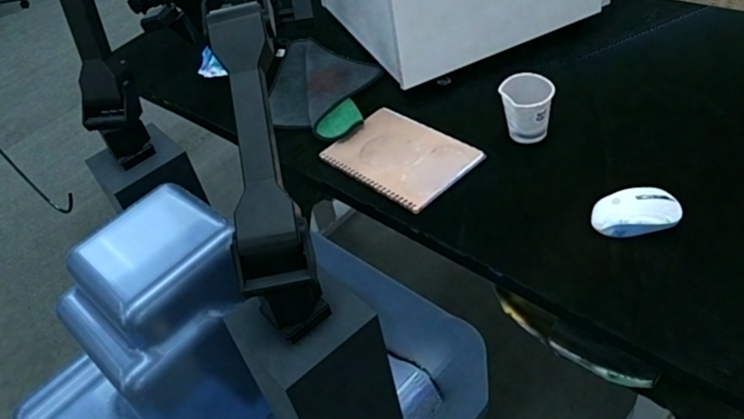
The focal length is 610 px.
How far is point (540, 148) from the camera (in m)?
0.882
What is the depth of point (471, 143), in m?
0.922
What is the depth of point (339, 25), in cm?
128.1
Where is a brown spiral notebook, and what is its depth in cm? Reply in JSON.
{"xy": [389, 145], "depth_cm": 94.4}
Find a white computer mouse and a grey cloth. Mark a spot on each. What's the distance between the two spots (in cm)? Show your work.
White computer mouse: pixel (629, 215), depth ≈ 72.3 cm
Grey cloth: pixel (304, 73), depth ≈ 115.9 cm
Difference in the image plane ≈ 47.0 cm
Depth difference = 115.9 - 72.3 = 43.6 cm
Distance = √(difference in the image plane² + depth difference²) = √(47.0² + 43.6²) = 64.1 cm
